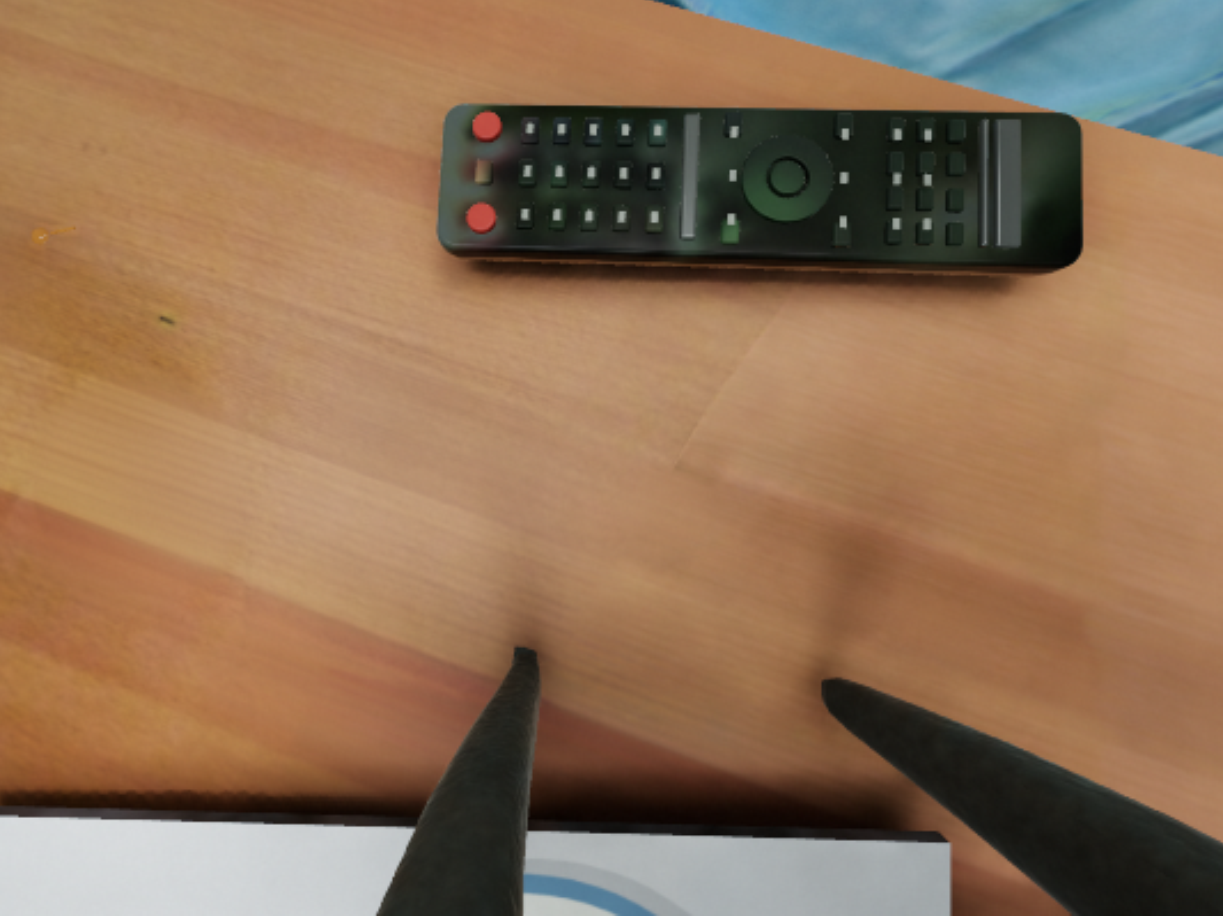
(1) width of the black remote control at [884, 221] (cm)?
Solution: Roughly 4 cm.
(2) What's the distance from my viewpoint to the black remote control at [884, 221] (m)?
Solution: Roughly 0.12 m.
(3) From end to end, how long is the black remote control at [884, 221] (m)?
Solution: Roughly 0.17 m.
